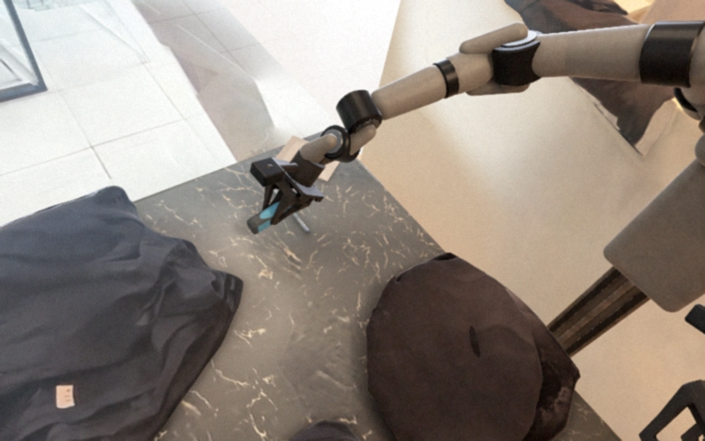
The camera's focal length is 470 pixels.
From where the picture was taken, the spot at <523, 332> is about 79.9 cm away.
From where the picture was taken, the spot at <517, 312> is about 82.1 cm away.
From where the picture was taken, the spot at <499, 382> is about 73.7 cm away.
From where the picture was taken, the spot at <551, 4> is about 124.9 cm away.
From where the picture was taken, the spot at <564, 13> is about 123.5 cm away.
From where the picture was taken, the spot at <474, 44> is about 77.6 cm away.
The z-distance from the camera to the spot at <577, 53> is 71.3 cm.
